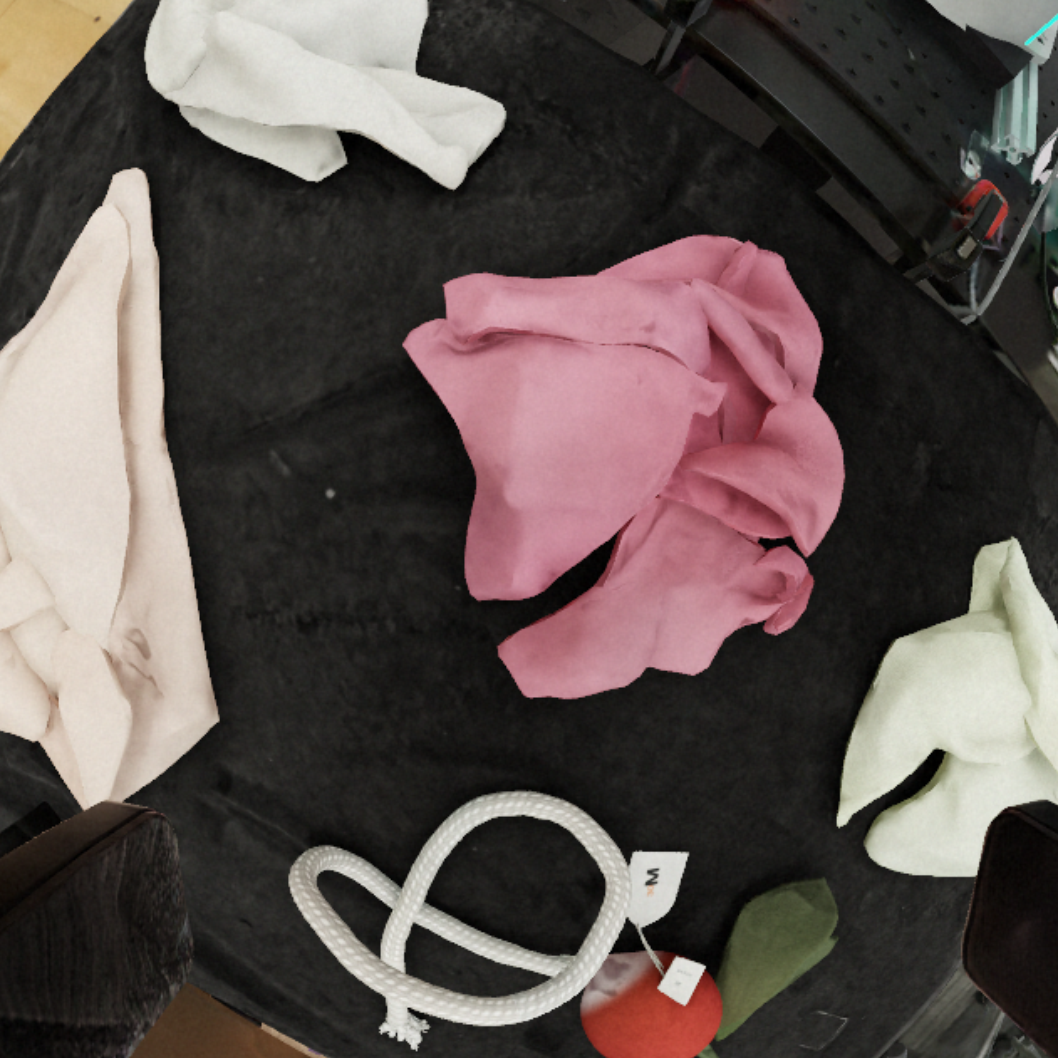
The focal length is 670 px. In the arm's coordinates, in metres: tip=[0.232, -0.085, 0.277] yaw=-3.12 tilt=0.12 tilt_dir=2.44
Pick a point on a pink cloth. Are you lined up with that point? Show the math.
Pink cloth: pixel (555, 463)
Spot straight below the gripper: (507, 594)
Gap right in the picture ≈ 0.015 m
Gap up in the picture ≈ 0.053 m
Picture right, in the arm's axes = (cos(yaw), sin(yaw)) = (cos(-3.12), sin(-3.12)) = (-1.000, -0.022)
Picture up, in the arm's axes = (-sin(yaw), cos(yaw)) = (0.022, -1.000)
Move = gap right × picture right + gap up × picture up = 0.015 × (-1.000, -0.022) + 0.053 × (0.022, -1.000) = (-0.014, -0.053) m
Goal = tip + move = (0.232, -0.085) + (-0.014, -0.053) = (0.218, -0.138) m
Distance to move = √((-0.014)² + (-0.053)²) = 0.055 m
Lined up (within 0.02 m)? 0.055 ≥ 0.02, so no
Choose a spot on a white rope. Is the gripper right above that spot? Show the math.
White rope: pixel (601, 845)
Spot straight below the gripper: (507, 594)
Gap right in the picture ≈ 0.044 m
Gap up in the picture ≈ -0.126 m
Picture right, in the arm's axes = (cos(yaw), sin(yaw)) = (cos(-3.12), sin(-3.12)) = (-1.000, -0.022)
Picture up, in the arm's axes = (-sin(yaw), cos(yaw)) = (0.022, -1.000)
Move = gap right × picture right + gap up × picture up = 0.044 × (-1.000, -0.022) + (-0.126) × (0.022, -1.000) = (-0.047, 0.125) m
Goal = tip + move = (0.232, -0.085) + (-0.047, 0.125) = (0.185, 0.040) m
Distance to move = √((-0.047)² + 0.125²) = 0.134 m
Lined up (within 0.02 m)? 0.134 ≥ 0.02, so no
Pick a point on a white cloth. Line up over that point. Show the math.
White cloth: pixel (279, 46)
Spot straight below the gripper: (507, 594)
Gap right in the picture ≈ -0.106 m
Gap up in the picture ≈ 0.238 m
Picture right, in the arm's axes = (cos(yaw), sin(yaw)) = (cos(-3.12), sin(-3.12)) = (-1.000, -0.022)
Picture up, in the arm's axes = (-sin(yaw), cos(yaw)) = (0.022, -1.000)
Move = gap right × picture right + gap up × picture up = -0.106 × (-1.000, -0.022) + 0.238 × (0.022, -1.000) = (0.111, -0.236) m
Goal = tip + move = (0.232, -0.085) + (0.111, -0.236) = (0.343, -0.321) m
Distance to move = √(0.111² + (-0.236)²) = 0.261 m
Lined up before the move (within 0.02 m)? 0.261 ≥ 0.02, so no
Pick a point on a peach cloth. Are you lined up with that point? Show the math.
Peach cloth: pixel (91, 641)
Spot straight below the gripper: (507, 594)
Gap right in the picture ≈ -0.190 m
Gap up in the picture ≈ -0.025 m
Picture right, in the arm's axes = (cos(yaw), sin(yaw)) = (cos(-3.12), sin(-3.12)) = (-1.000, -0.022)
Picture up, in the arm's axes = (-sin(yaw), cos(yaw)) = (0.022, -1.000)
Move = gap right × picture right + gap up × picture up = -0.190 × (-1.000, -0.022) + (-0.025) × (0.022, -1.000) = (0.189, 0.029) m
Goal = tip + move = (0.232, -0.085) + (0.189, 0.029) = (0.421, -0.056) m
Distance to move = √(0.189² + 0.029²) = 0.191 m
Lined up (within 0.02 m)? 0.191 ≥ 0.02, so no
